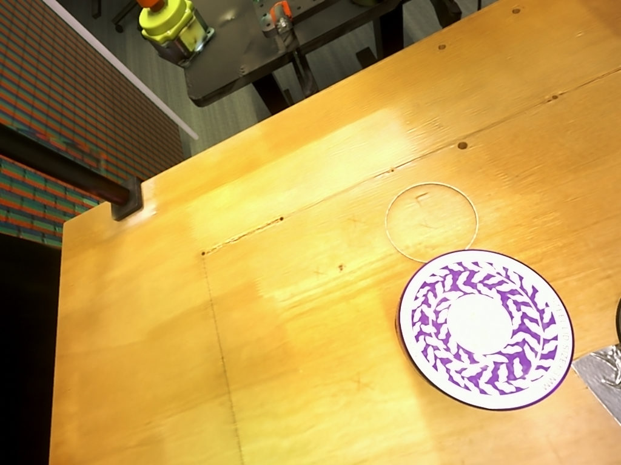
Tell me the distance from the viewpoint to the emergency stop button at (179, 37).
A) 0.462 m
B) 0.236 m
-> A
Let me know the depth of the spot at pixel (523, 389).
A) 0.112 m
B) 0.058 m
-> A
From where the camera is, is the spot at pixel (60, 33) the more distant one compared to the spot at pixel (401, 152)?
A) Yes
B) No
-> A
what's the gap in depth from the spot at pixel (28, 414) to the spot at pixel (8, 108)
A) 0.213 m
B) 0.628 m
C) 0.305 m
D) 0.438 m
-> C
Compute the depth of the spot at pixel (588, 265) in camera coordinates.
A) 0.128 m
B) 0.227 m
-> B
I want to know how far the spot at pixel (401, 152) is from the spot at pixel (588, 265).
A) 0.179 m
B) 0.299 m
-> A
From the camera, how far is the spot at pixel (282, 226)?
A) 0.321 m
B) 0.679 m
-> A
